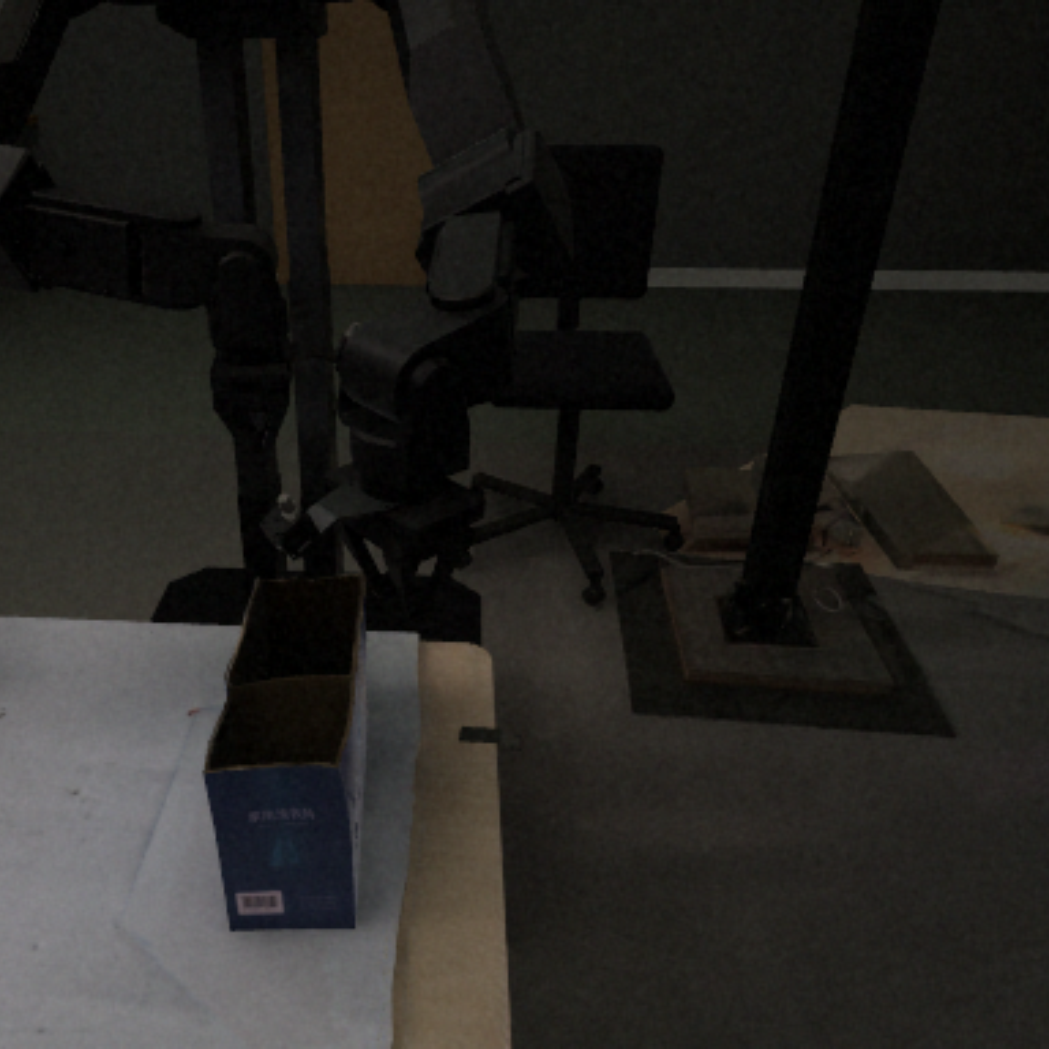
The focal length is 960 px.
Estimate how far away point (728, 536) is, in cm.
243.3
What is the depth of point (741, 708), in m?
1.904
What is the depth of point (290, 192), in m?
1.207
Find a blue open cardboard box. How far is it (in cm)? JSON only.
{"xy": [258, 774], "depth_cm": 64.2}
